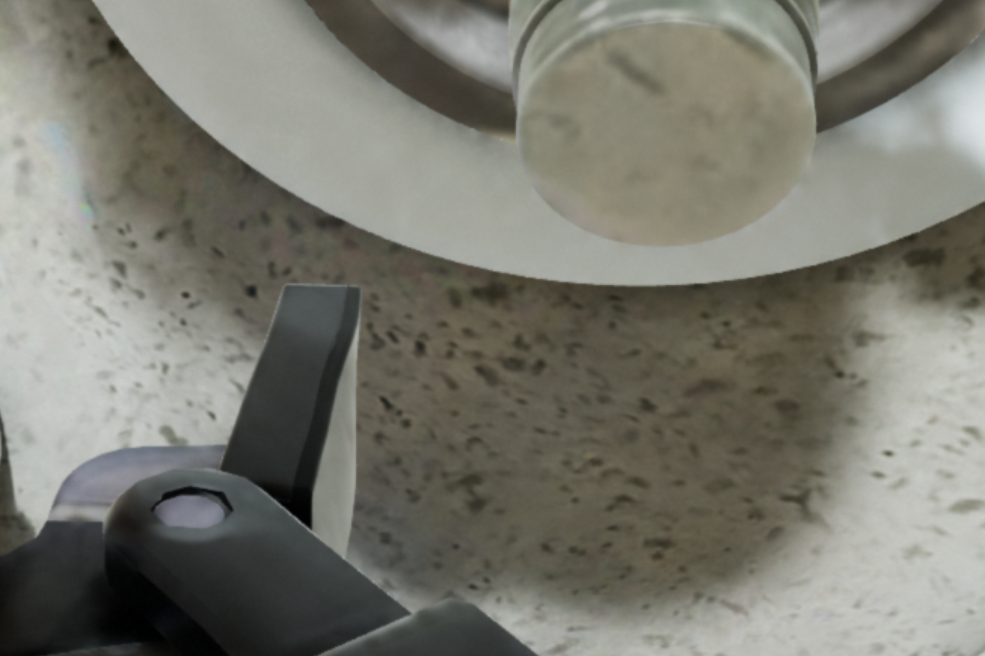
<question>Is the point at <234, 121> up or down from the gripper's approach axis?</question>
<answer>down</answer>
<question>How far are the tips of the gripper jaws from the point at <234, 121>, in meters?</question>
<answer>0.205</answer>
